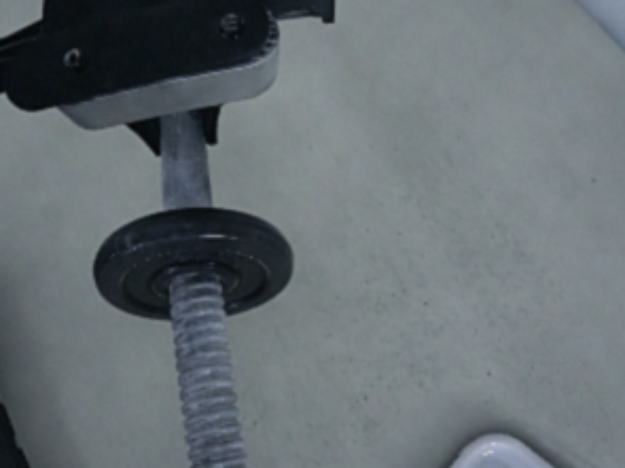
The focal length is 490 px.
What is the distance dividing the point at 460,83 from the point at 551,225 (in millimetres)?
153

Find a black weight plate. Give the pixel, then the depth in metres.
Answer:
(253, 278), 0.225 metres

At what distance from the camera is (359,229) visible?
368mm

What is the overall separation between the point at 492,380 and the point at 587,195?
18.8 centimetres

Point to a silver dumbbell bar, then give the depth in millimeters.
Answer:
(189, 320), 197 millimeters

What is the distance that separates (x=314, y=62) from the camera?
0.427 meters

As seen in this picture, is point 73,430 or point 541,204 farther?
point 541,204

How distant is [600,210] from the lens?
37.8 cm

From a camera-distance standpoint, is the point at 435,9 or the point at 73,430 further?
the point at 435,9

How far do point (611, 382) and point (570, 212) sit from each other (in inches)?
5.75

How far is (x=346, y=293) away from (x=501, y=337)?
0.399ft

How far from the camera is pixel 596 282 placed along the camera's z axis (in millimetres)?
355

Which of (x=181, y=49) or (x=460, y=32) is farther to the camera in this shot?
(x=460, y=32)

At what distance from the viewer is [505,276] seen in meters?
0.356

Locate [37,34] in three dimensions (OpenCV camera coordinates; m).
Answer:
(-0.126, -0.093, 0.187)

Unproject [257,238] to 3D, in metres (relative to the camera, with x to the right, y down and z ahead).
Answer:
(-0.022, 0.002, 0.192)

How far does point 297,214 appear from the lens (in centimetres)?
37.2

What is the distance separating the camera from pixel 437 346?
0.337 m

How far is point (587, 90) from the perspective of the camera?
0.427m
